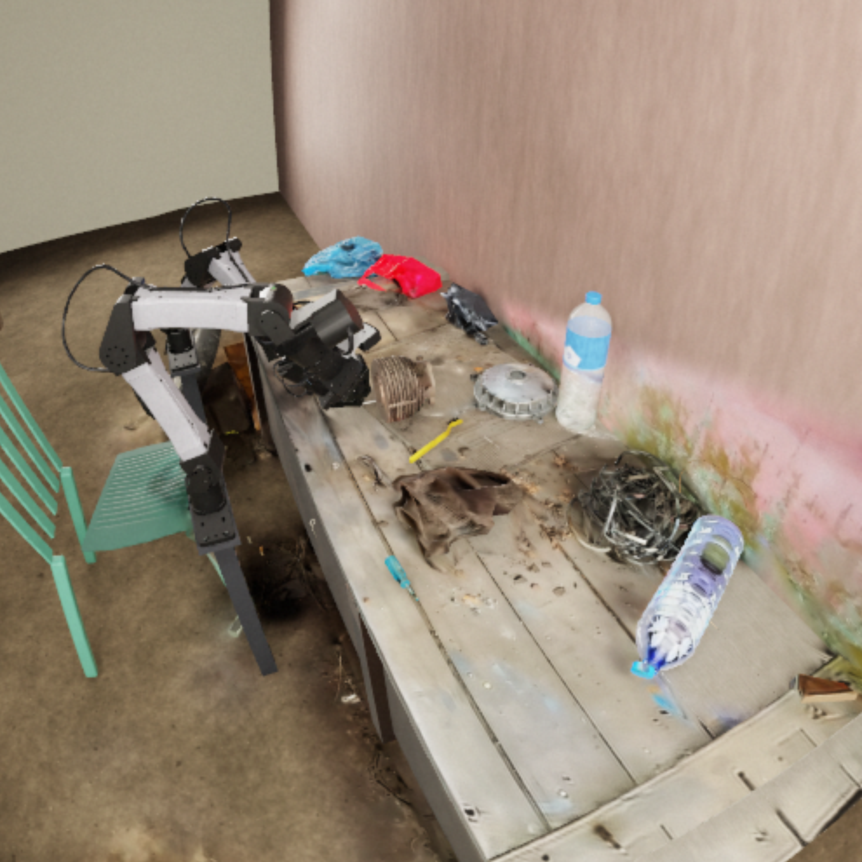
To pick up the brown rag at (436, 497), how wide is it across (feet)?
0.8 feet
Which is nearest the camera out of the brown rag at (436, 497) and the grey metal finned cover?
the brown rag
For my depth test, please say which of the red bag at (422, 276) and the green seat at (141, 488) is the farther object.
the red bag
